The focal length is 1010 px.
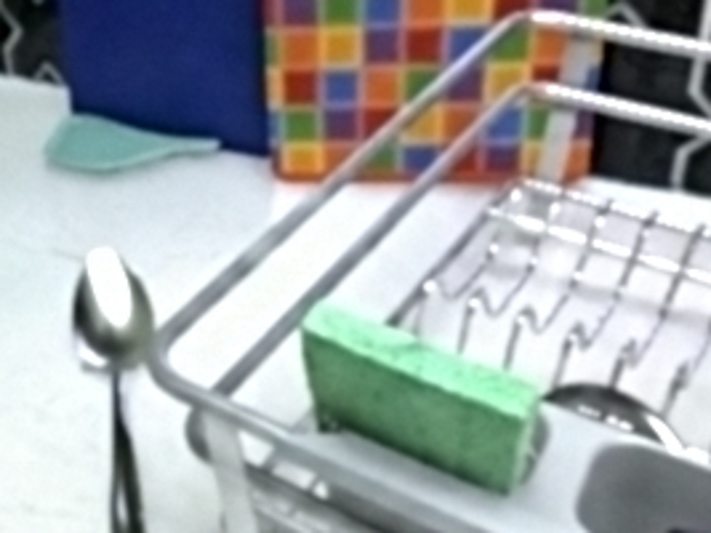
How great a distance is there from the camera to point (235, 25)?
2.575ft

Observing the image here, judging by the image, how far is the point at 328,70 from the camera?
28.98 inches

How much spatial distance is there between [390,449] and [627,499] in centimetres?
8.3

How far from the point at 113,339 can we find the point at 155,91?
328 millimetres

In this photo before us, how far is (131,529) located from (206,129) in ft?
1.493

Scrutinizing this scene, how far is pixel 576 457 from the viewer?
0.320m

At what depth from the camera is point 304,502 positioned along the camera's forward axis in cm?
35.9

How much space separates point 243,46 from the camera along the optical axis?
78.9cm

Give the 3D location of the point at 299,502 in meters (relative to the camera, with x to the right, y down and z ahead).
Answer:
(-0.021, 0.084, 0.360)

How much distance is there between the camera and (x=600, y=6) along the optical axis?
711 millimetres

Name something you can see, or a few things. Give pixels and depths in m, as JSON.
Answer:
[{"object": "large metal spoon", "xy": [115, 345], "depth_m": 0.577}, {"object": "green sponge", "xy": [390, 390], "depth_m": 0.293}, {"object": "grey cutlery holder", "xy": [611, 531], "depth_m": 0.361}]

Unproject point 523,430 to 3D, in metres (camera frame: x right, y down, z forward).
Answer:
(0.042, 0.043, 0.275)

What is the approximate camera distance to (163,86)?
0.838 meters

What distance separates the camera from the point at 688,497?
1.091ft

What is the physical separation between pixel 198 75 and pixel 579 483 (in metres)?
0.586
